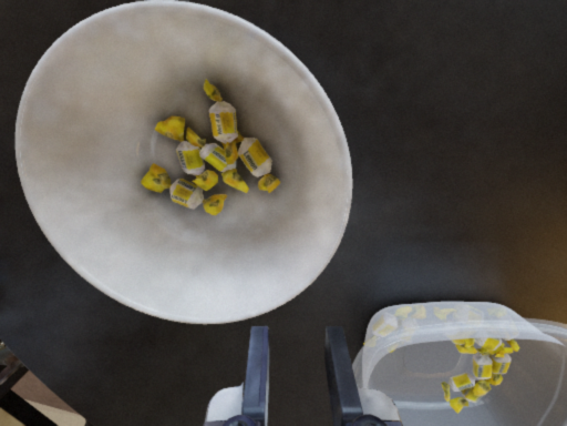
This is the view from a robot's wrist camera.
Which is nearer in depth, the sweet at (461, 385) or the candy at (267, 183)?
Comparing how far the sweet at (461, 385) and the candy at (267, 183) are from the camera, the nearer is the candy.
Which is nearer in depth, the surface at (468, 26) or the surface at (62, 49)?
Comparing how far the surface at (468, 26) and the surface at (62, 49) are from the camera, the nearer is the surface at (62, 49).
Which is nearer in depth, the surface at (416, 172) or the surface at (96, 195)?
Comparing how far the surface at (416, 172) and the surface at (96, 195) are from the camera, the nearer is the surface at (96, 195).
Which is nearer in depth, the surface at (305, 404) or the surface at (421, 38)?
Comparing how far the surface at (305, 404) and the surface at (421, 38) are from the camera, the nearer is the surface at (421, 38).
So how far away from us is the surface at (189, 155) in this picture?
The distance between the lens and the surface at (189, 155) is 0.192 m.
